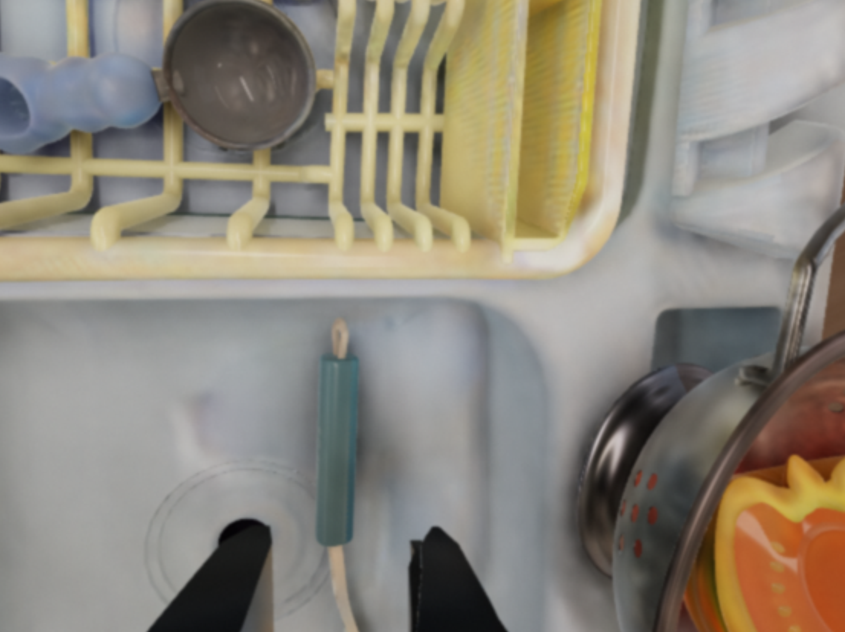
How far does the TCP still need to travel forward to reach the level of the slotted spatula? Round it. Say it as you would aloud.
Four centimetres

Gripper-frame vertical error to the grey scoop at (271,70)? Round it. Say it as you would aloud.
Thirteen centimetres up

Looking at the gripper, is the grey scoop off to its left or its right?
Left

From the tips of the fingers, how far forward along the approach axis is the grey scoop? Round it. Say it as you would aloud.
Three centimetres

